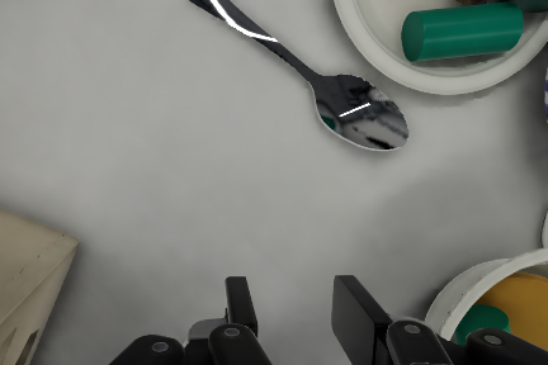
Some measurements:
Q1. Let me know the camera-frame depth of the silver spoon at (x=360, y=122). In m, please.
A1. 0.292 m

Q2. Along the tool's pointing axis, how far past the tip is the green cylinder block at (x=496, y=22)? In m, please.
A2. 0.118 m

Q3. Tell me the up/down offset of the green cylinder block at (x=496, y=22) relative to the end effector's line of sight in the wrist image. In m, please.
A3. up by 0.111 m

